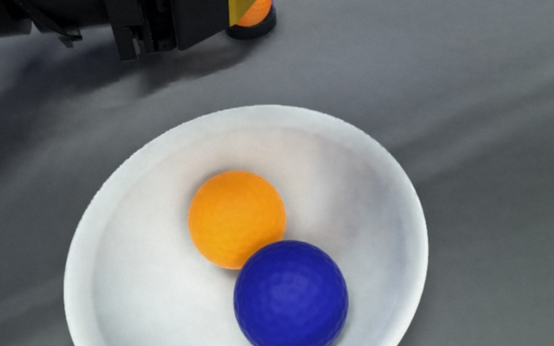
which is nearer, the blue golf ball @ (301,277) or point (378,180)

Measured from the camera, the closer of the blue golf ball @ (301,277) and point (378,180) is the blue golf ball @ (301,277).

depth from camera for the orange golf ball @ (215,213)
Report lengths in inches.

The z-distance from the camera to the orange golf ball @ (215,213) is 5.5 inches.

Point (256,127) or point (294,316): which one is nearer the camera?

Between point (256,127) and point (294,316), the lens is nearest to point (294,316).

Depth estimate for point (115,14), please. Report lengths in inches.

From where the picture was taken, point (115,14) is about 8.7 inches away.

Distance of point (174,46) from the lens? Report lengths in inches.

The distance from the camera to point (174,46) is 10.0 inches.

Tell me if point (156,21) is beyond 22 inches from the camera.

No

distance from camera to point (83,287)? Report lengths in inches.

The camera is separated from point (83,287) by 4.8 inches.

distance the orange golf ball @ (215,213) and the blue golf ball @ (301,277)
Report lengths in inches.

Measured in 3D, the distance from the orange golf ball @ (215,213) to the blue golf ball @ (301,277) is 1.5 inches.

